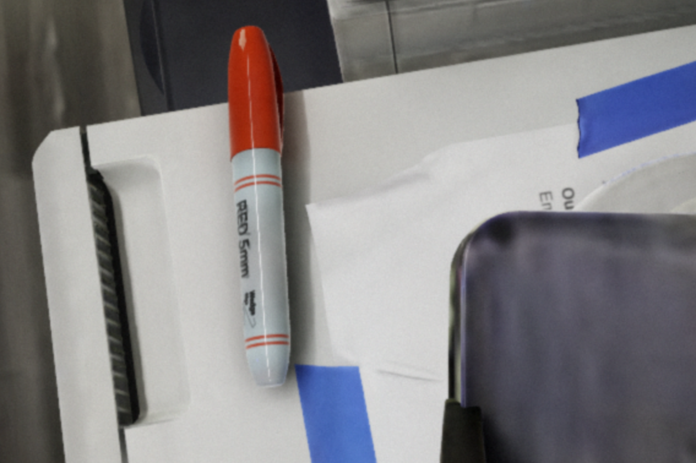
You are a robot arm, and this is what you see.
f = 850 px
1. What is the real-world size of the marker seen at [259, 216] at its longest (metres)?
about 0.088 m
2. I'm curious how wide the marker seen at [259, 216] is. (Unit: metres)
about 0.018 m
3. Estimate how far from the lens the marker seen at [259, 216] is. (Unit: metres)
about 0.312 m
